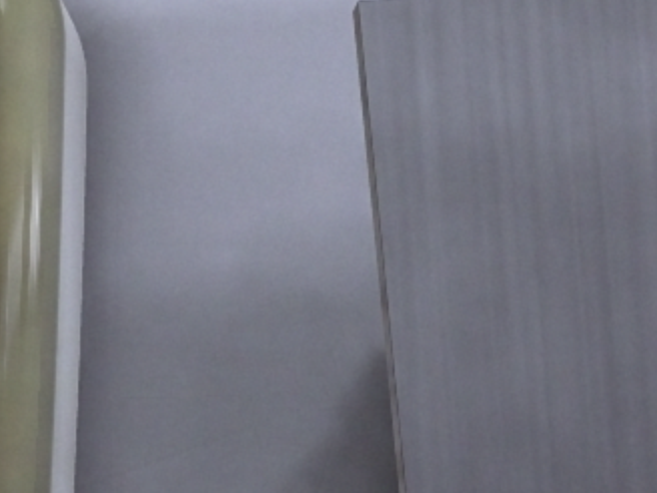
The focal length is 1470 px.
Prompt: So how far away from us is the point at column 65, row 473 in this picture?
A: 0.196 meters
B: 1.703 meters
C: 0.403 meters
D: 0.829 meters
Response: A: 0.196 meters

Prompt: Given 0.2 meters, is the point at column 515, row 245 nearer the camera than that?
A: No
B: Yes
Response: B: Yes

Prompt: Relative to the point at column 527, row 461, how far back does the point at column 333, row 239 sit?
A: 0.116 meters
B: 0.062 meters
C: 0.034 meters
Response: A: 0.116 meters

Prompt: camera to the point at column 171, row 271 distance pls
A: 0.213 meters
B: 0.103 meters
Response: A: 0.213 meters

